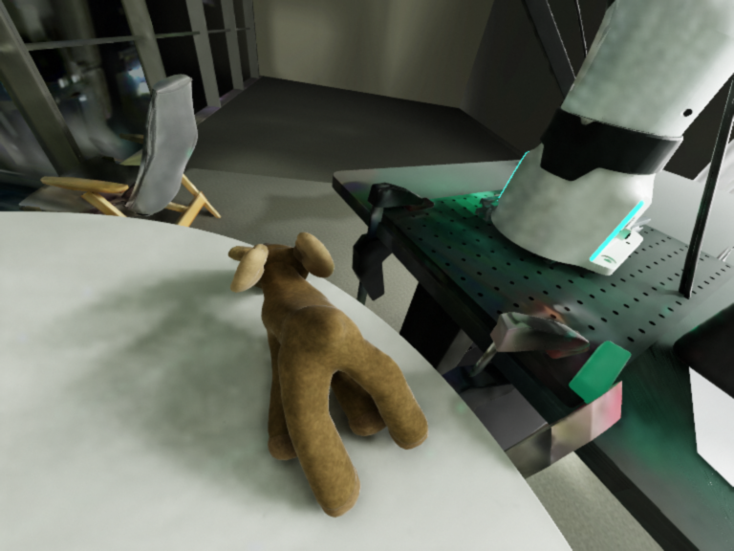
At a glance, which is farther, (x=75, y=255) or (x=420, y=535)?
(x=75, y=255)

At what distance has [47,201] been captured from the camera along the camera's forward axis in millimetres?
1418

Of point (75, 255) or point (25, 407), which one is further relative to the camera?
point (75, 255)

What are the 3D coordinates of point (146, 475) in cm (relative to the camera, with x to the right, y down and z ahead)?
(-13.2, 12.0, 16.4)

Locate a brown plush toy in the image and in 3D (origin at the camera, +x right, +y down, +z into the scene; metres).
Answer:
(316, 335), at (-0.025, 0.030, 0.138)

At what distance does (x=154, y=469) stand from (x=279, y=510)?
8.1 cm

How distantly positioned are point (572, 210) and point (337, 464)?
335 mm

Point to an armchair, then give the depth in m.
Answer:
[176,137], 1.378 m

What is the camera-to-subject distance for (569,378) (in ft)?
0.715

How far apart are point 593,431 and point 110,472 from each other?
0.306 metres

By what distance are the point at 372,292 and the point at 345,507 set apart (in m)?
0.333

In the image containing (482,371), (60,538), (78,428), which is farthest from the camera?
(482,371)

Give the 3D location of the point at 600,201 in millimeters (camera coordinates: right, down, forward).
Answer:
(246, -78, 288)

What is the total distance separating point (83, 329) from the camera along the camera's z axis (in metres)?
0.225

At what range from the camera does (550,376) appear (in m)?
0.219

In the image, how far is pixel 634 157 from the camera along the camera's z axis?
0.849ft

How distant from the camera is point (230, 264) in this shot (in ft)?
1.006

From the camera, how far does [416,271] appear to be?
33.1 centimetres

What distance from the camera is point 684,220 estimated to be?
0.566 metres
